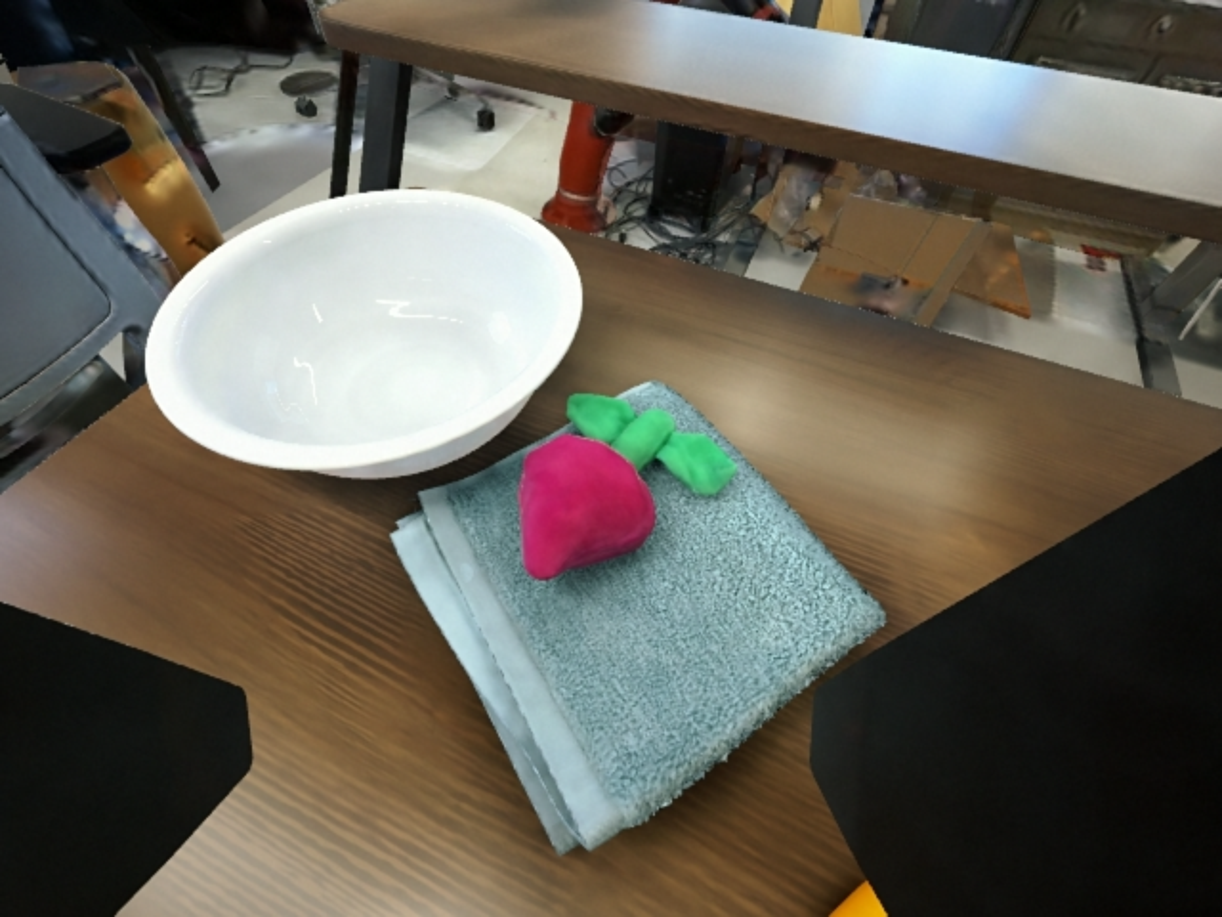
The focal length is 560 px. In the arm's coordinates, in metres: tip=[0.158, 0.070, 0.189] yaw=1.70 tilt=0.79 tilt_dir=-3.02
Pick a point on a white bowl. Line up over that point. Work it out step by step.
White bowl: pixel (300, 333)
Spot straight below the gripper: (573, 807)
Error right in the picture ≈ -0.176 m
Error up in the picture ≈ 0.245 m
Picture right, in the arm's axes = (cos(yaw), sin(yaw)) = (cos(1.70), sin(1.70)) = (-0.129, 0.992)
Picture up, in the arm's axes = (-sin(yaw), cos(yaw)) = (-0.992, -0.129)
Move = error right × picture right + error up × picture up = -0.176 × (-0.129, 0.992) + 0.245 × (-0.992, -0.129) = (-0.220, -0.206) m
Target = tip + move = (0.158, 0.070) + (-0.220, -0.206) = (-0.062, -0.136) m
Length of the move = √((-0.220)² + (-0.206)²) = 0.301 m
Lined up already (within 0.02 m)? 0.301 ≥ 0.02, so no
